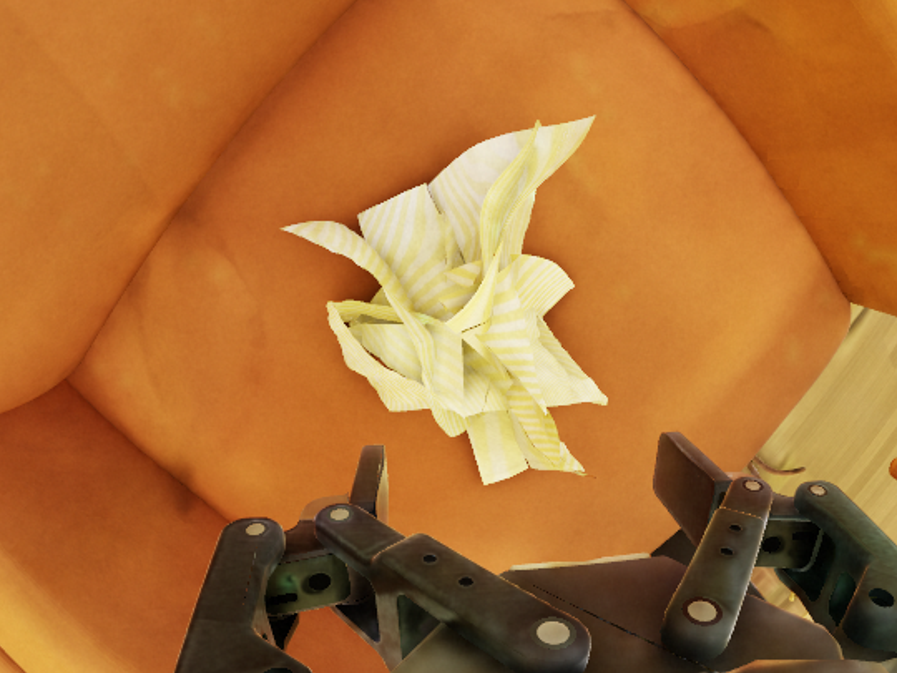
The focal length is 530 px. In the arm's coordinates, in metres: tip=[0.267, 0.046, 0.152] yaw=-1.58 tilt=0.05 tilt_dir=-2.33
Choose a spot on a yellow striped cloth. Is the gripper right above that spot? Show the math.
Yellow striped cloth: pixel (460, 270)
Going straight down, the gripper lands at: (464, 328)
Gap right in the image ≈ -0.001 m
Gap up in the image ≈ 0.036 m
Image right, in the arm's axes = (cos(yaw), sin(yaw)) = (cos(-1.58), sin(-1.58)) = (-0.009, -1.000)
Image up, in the arm's axes = (-sin(yaw), cos(yaw)) = (1.000, -0.009)
Move = gap right * image right + gap up * image up = -0.001 * (-0.009, -1.000) + 0.036 * (1.000, -0.009) = (0.036, 0.001) m
Goal = tip + move = (0.267, 0.046) + (0.036, 0.001) = (0.303, 0.047) m
Distance to move = sqrt(0.036^2 + 0.001^2) = 0.036 m
Lined up (within 0.02 m)? 0.036 >= 0.02, so no
